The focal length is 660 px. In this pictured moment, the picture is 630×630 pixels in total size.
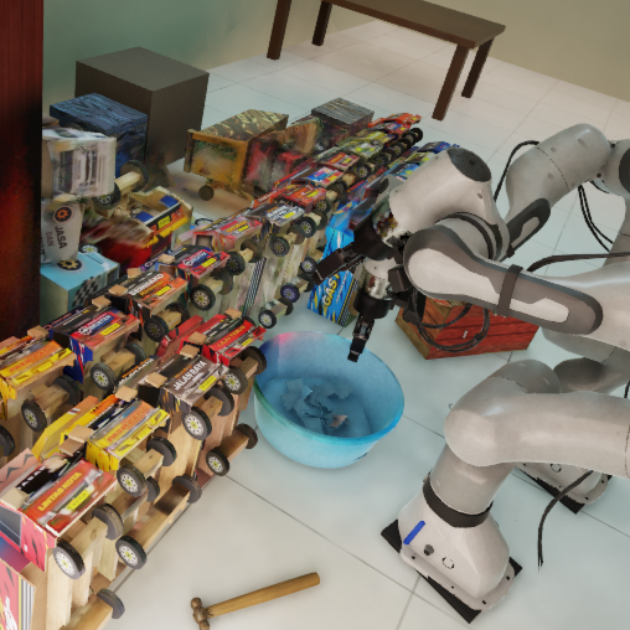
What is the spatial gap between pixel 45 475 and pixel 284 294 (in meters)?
0.942

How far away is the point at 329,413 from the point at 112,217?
0.621 metres

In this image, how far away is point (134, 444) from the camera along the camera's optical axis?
0.848 meters

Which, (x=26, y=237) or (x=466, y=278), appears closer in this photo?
(x=466, y=278)

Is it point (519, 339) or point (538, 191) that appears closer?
point (538, 191)

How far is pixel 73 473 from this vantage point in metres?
0.794

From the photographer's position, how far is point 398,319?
5.962ft

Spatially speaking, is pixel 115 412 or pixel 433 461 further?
pixel 433 461

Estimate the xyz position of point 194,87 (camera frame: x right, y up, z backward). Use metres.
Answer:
(-0.413, 0.779, -2.193)

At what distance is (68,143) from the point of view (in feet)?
3.612

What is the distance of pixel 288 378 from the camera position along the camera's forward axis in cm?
149.0

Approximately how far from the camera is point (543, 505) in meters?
1.434

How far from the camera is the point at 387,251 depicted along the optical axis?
3.472 feet

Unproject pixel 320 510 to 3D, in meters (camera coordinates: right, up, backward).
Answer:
(0.008, -0.367, -1.272)

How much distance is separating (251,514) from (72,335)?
0.480m

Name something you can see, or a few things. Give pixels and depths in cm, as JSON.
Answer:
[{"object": "red toy truck", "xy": [31, 552], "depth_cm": 76.8}, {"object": "blue basin", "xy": [342, 398], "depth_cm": 146.5}]

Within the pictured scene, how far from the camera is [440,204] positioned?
0.947 metres

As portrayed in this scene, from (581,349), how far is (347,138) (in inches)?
41.21
